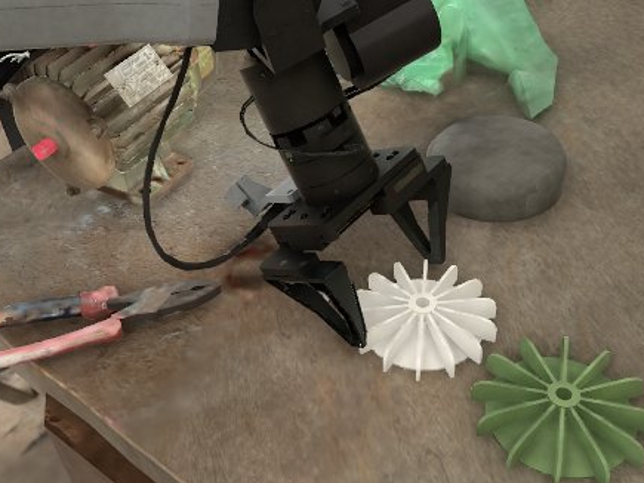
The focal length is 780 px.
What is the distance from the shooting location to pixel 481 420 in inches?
19.27

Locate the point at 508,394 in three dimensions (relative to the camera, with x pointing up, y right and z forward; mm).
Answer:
(-98, 120, 507)

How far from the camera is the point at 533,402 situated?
49.2 cm

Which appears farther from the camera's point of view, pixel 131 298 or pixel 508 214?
pixel 508 214

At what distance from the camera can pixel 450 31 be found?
78.1cm

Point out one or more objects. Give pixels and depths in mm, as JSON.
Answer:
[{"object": "white impeller", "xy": [419, 338], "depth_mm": 536}, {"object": "green impeller", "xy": [551, 409], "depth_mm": 487}, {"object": "pliers", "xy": [178, 298], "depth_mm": 588}]

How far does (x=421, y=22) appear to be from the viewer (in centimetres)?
49.9

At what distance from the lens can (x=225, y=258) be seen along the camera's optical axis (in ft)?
1.871

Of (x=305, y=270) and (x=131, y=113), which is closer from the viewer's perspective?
(x=305, y=270)

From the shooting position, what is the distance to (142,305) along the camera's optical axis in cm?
58.2

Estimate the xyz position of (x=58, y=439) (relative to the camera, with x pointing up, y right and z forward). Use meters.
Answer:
(-0.143, -0.191, 0.557)

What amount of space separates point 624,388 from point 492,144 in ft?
0.809

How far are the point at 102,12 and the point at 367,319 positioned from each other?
0.919ft

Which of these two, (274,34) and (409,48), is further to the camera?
(409,48)

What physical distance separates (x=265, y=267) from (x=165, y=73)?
0.753 feet

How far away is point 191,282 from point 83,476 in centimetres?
16.5

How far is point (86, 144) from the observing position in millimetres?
628

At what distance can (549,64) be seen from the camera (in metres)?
0.797
